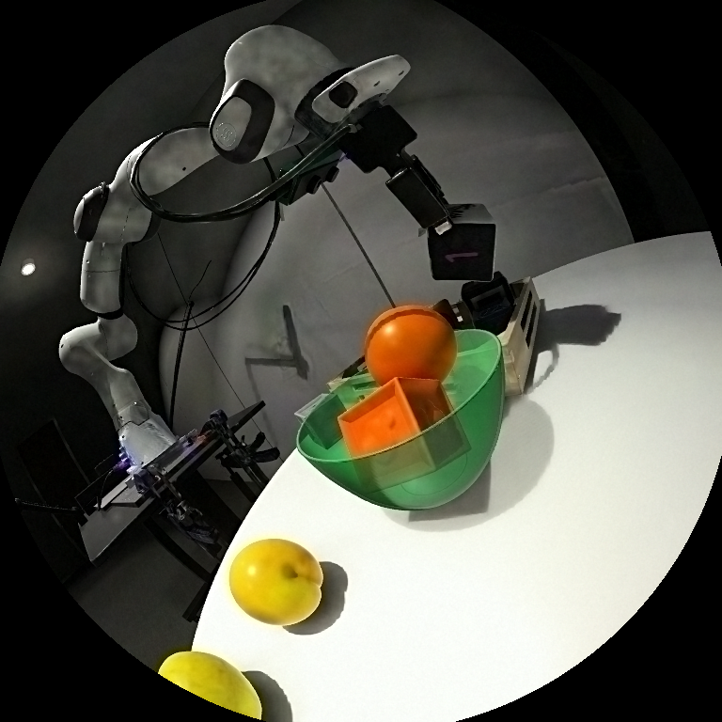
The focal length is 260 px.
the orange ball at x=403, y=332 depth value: 6.7in
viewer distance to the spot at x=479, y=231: 8.8in
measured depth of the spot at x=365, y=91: 4.7in
